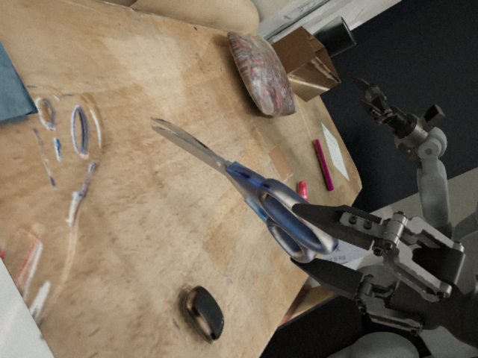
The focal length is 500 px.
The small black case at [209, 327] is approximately 0.052 metres in width.
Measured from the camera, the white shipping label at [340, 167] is 1.304 metres away.
